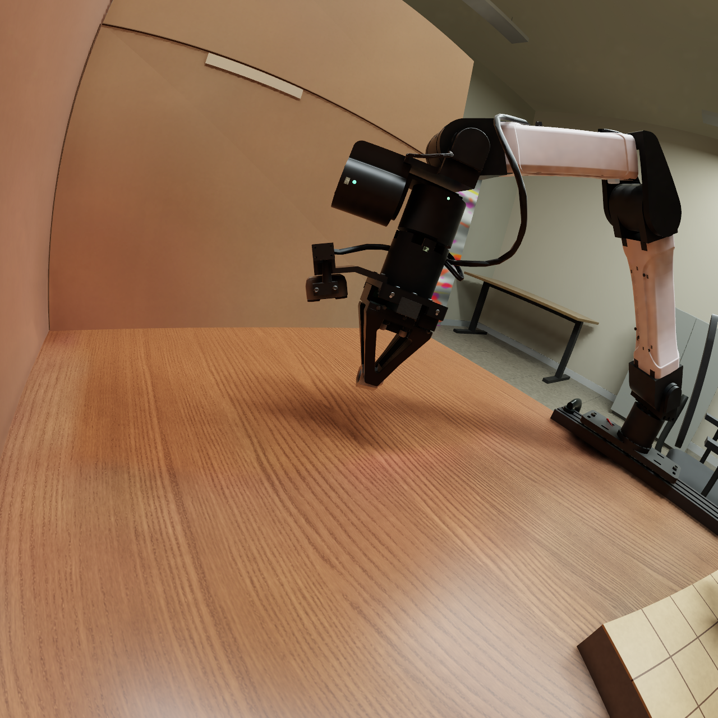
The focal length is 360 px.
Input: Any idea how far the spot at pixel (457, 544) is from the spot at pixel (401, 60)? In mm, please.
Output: Approx. 820mm
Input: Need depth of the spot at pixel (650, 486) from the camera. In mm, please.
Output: Approx. 417mm
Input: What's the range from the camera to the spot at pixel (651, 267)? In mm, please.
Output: Approx. 334mm
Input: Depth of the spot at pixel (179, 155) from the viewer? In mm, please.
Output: Approx. 444mm
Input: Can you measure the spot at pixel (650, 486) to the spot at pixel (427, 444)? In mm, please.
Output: Approx. 387mm
